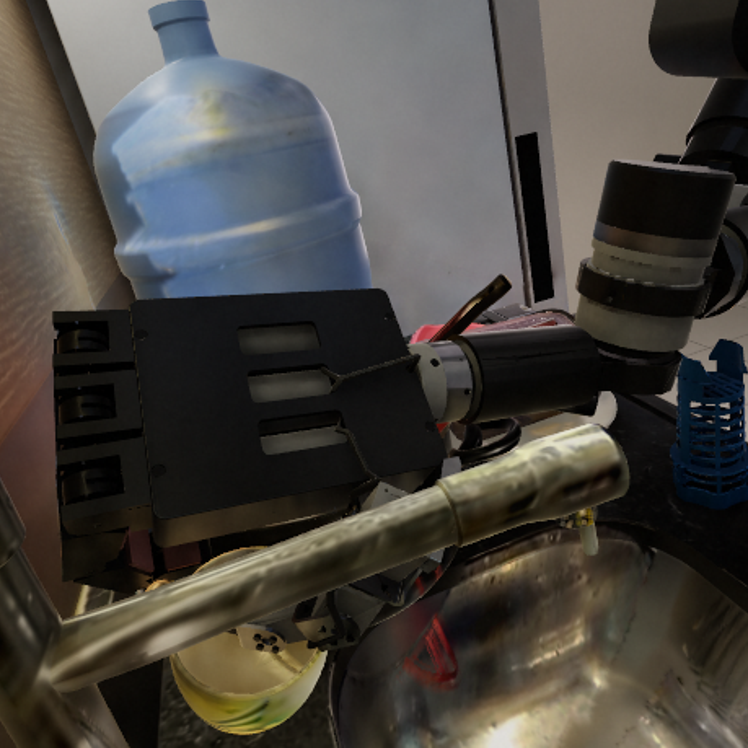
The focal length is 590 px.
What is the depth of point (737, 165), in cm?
57.8
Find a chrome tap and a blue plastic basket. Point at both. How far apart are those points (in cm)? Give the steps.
Chrome tap: pixel (175, 611), depth ~ 17.1 cm
Blue plastic basket: pixel (729, 352), depth ~ 48.9 cm
Difference in the image plane ~ 34.5 cm
Depth difference = 48.9 - 17.1 = 31.8 cm
Straight-line distance = sqrt(difference in the image plane**2 + depth difference**2) = sqrt(34.5**2 + 31.8**2) = 46.9 cm
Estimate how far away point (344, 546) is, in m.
0.18
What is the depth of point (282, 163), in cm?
58.6
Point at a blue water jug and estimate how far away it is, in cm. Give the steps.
Position in the image: (206, 127)
Edges: (94, 171), (335, 134)
Size in pixels = sqrt((335 - 94)**2 + (171 - 134)**2) = 244 px
Physical size ~ 24.8 cm
Distance = focal length * physical size / size in pixels = 590 * 24.8 / 244 = 60.0 cm
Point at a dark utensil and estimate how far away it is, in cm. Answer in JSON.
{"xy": [483, 297], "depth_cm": 53.9}
